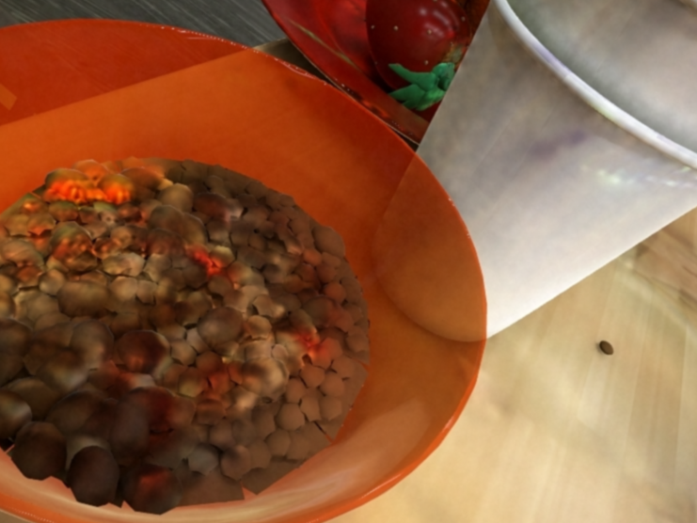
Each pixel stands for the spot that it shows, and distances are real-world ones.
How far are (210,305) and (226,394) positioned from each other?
0.81 inches

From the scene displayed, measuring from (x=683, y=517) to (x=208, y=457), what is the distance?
0.498ft

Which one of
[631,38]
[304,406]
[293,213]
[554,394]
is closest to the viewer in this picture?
[631,38]

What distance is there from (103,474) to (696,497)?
0.594 feet

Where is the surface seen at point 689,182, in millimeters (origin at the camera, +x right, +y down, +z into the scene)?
(70, -16, 106)

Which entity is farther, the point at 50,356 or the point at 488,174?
the point at 488,174

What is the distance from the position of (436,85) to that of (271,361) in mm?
168

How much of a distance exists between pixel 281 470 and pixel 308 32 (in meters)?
0.177

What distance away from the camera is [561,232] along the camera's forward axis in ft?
0.401

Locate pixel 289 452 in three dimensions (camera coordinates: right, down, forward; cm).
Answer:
(-1.2, 4.0, 10.7)

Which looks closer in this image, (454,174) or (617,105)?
(617,105)

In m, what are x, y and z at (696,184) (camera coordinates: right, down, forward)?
(0.072, -0.016, 0.107)

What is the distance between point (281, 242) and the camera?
0.464 ft

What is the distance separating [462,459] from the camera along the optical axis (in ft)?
0.467

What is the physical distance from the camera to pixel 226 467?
100 mm

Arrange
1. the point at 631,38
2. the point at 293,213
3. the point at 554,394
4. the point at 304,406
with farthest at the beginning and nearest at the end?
the point at 554,394
the point at 293,213
the point at 304,406
the point at 631,38

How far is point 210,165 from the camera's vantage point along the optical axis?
0.151 m

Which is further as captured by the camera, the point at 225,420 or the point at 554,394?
the point at 554,394

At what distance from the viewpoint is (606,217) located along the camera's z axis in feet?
0.382

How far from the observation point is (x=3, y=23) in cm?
167.9

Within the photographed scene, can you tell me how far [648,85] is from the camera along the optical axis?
0.095 m

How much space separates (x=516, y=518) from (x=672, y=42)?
0.118m

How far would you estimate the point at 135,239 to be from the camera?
12.1 centimetres
